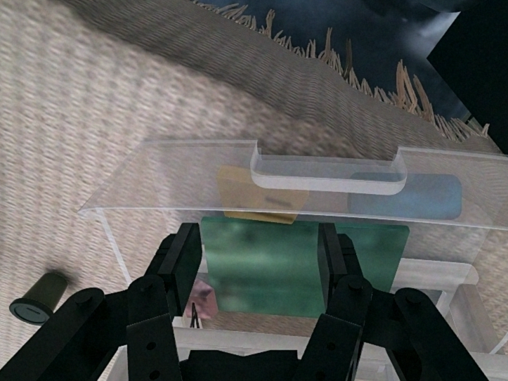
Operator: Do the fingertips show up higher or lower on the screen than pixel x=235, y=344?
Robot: higher
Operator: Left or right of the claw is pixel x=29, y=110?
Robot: left
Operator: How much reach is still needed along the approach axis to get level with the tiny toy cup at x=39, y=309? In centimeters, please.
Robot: about 4.5 cm
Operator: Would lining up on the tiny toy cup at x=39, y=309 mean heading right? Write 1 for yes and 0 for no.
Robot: 0
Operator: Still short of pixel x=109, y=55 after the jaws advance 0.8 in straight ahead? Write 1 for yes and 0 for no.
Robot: 1
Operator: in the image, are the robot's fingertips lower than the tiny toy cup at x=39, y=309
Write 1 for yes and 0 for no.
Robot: 0
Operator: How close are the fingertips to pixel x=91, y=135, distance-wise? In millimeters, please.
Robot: about 113 mm
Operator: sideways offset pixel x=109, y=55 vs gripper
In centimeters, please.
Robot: left 7.2 cm
